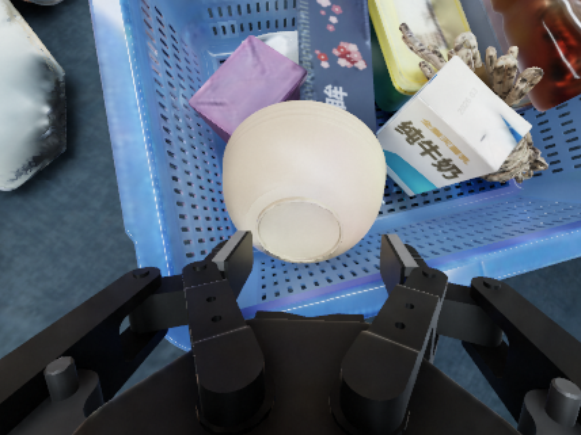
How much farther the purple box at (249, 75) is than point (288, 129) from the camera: 3.5 centimetres.
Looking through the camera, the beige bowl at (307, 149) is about 15.1 centimetres away.
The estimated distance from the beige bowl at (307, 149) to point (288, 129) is 1.7 centimetres.
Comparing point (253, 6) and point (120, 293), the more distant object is point (253, 6).
